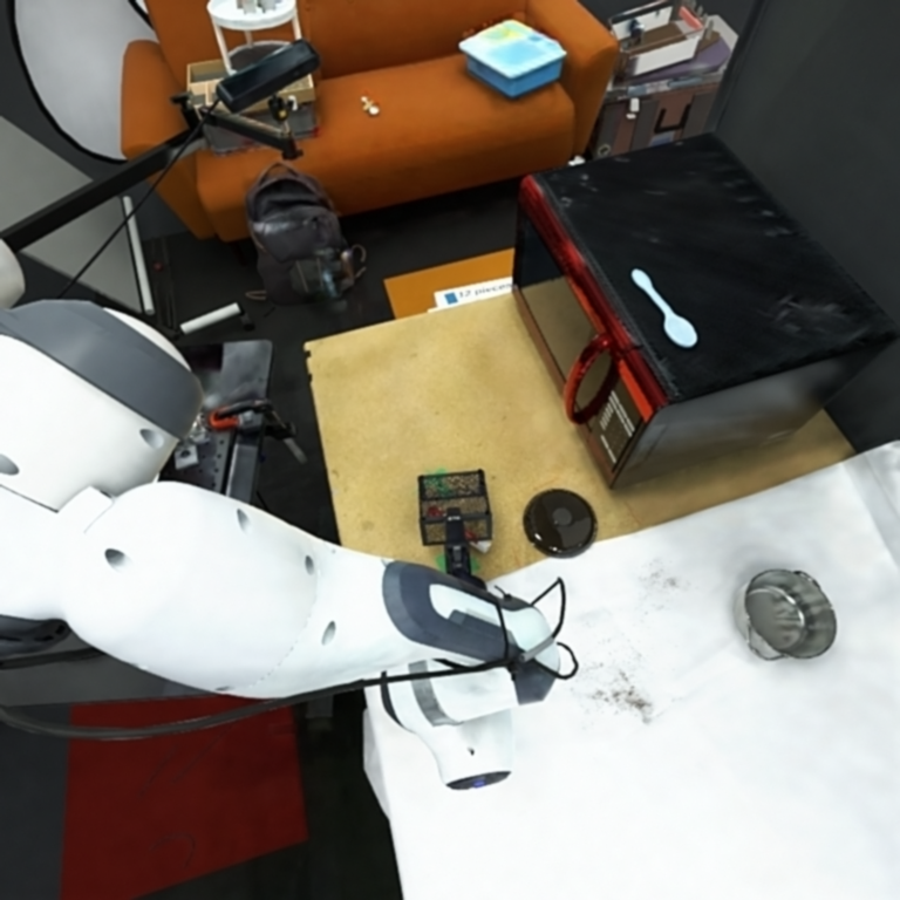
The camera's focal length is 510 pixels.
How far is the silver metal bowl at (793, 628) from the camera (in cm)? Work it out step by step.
Real span ~ 12.6 cm
Opposite edges: (781, 569), (787, 658)
Apparent span = sqrt((787 - 781)**2 + (658 - 569)**2) = 89 px
Depth = focal length * real span / apparent span = 510 * 12.6 / 89 = 72.2 cm
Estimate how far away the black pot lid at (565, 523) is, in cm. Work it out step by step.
Real span ~ 12.3 cm
Opposite edges: (522, 523), (597, 523)
Apparent span = 597 - 522 = 75 px
Depth = focal length * real span / apparent span = 510 * 12.3 / 75 = 83.6 cm
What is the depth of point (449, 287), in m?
2.106
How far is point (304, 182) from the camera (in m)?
1.843
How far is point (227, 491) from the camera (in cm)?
78.7
